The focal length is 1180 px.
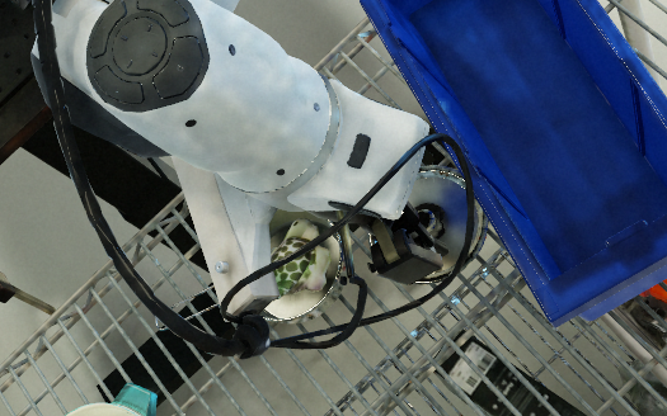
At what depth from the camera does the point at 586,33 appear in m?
0.850

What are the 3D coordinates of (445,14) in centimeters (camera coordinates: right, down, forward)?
(9.4, -16.2, 98.4)

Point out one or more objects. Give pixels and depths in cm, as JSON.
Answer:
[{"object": "blue plastic bin", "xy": [604, 133], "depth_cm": 89.7}]

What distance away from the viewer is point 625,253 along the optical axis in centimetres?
72.7

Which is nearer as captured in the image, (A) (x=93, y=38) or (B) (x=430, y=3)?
(A) (x=93, y=38)

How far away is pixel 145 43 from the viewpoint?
612mm

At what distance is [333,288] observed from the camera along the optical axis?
0.908 meters

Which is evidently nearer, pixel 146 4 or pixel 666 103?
pixel 146 4

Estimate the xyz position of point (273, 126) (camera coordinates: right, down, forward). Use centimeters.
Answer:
(-3.3, -4.6, 65.4)

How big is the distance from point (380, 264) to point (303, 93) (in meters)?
0.162

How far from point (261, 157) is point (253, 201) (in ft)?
0.340

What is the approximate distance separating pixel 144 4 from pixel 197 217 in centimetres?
21.2

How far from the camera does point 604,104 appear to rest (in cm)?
90.6

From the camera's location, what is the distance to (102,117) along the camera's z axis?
2.219 ft

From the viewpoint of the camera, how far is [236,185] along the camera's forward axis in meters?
0.712

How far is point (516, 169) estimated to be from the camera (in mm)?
914

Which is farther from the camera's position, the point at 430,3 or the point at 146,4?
the point at 430,3

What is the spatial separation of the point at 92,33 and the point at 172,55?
0.053 meters
